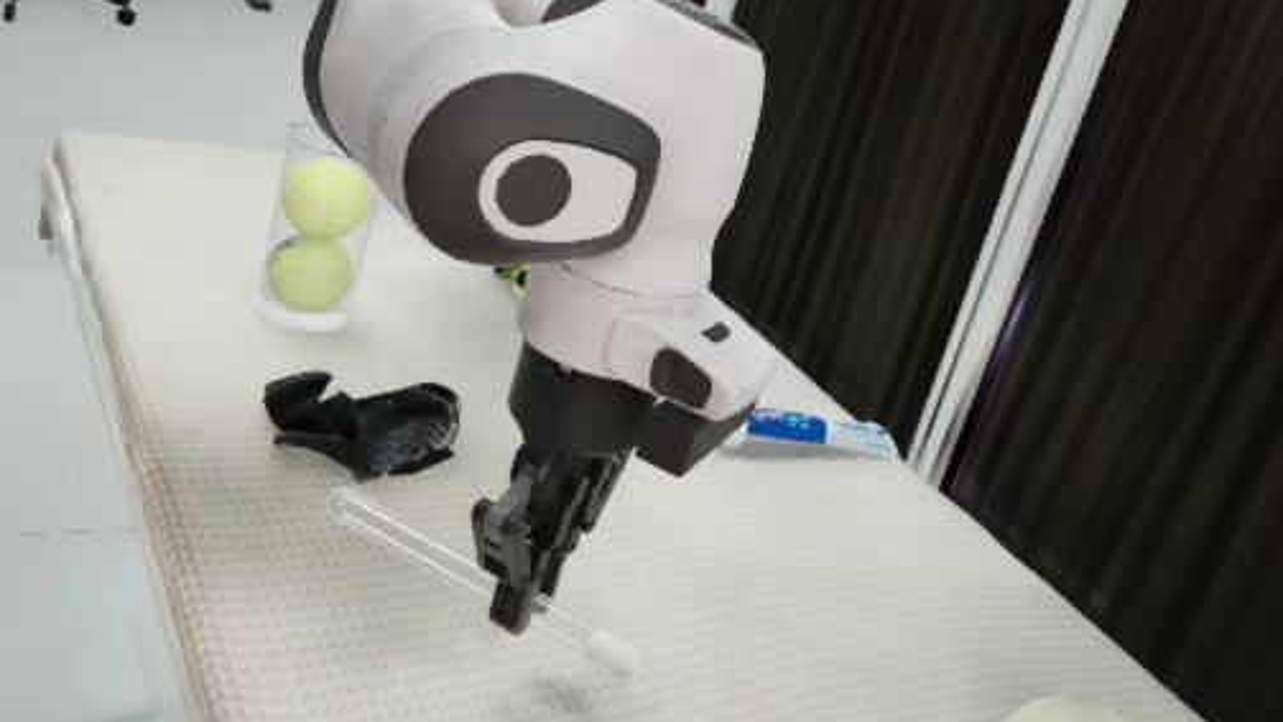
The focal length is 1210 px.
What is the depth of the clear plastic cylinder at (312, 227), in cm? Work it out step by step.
True size ≈ 7.3 cm
Edge pixels: (273, 219), (369, 240)
Apparent size = √((369 - 273)² + (240 - 219)²) = 98 px
Distance = focal length × true size / apparent size = 1210 × 7.3 / 98 = 90.1 cm
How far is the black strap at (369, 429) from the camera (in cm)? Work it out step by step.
True size ≈ 12.1 cm
Edge pixels: (270, 419), (453, 439)
Apparent size = √((453 - 270)² + (439 - 419)²) = 184 px
Distance = focal length × true size / apparent size = 1210 × 12.1 / 184 = 79.6 cm
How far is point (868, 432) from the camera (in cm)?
108.4
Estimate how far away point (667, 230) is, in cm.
56.0
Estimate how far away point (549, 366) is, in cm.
59.1
